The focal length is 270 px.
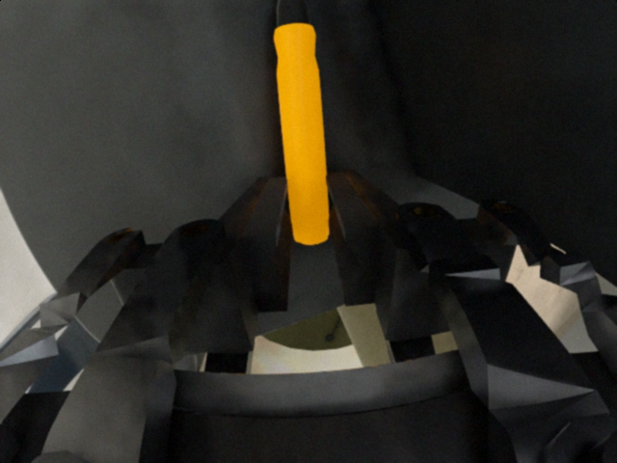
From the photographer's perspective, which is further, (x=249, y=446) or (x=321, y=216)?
(x=321, y=216)

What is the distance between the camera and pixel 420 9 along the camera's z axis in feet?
0.215

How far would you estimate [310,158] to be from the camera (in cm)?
9.1

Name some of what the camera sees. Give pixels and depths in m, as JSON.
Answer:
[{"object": "yellow screwdriver", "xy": [306, 164], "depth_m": 0.091}]

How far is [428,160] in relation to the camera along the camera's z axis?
0.366 ft

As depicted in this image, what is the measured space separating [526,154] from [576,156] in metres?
0.018

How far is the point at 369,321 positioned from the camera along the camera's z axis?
0.309 metres

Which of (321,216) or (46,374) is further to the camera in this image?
(46,374)

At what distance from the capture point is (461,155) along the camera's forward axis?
0.087 m

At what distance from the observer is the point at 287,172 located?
9.6 cm

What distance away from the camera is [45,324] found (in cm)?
2.5

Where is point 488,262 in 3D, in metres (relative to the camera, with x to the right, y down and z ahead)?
(0.024, 0.004, 0.029)

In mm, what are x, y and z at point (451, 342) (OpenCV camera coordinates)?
(142, 111, 222)

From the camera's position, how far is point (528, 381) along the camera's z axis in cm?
1.4

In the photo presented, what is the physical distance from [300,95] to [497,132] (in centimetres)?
6.6

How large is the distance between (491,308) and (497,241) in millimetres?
29

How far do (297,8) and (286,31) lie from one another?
0.034ft

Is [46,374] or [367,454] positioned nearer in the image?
[367,454]
